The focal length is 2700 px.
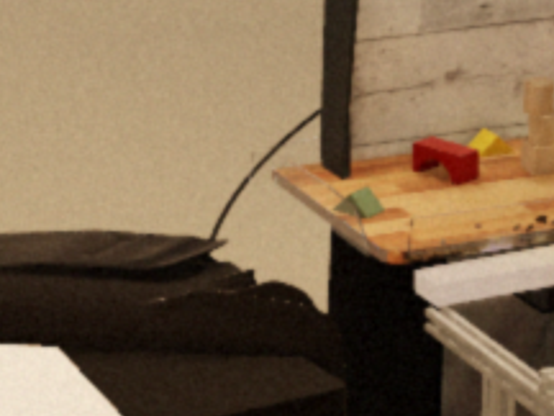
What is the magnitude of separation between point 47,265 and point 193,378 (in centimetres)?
21.2

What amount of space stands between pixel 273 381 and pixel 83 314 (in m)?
0.186

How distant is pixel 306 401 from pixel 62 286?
27.2cm

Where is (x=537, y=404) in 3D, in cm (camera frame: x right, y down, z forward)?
(20.5, 15.5, 214.7)

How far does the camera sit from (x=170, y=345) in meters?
2.312

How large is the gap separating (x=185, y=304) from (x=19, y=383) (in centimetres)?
17.7

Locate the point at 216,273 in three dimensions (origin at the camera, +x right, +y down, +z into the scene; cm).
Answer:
(-5.4, 5.8, 241.4)

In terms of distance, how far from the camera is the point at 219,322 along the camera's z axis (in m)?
2.322

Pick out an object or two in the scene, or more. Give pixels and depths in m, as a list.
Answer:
- black jacket [44, 276]: 2.398 m
- red arch block [424, 155]: 2.600 m

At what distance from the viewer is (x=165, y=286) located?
7.817 ft

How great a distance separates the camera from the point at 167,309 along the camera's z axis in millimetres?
2333

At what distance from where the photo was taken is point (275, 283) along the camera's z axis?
2366 mm

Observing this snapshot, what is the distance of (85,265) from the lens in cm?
239.4

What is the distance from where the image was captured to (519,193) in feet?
8.392

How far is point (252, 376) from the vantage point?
7.451 feet
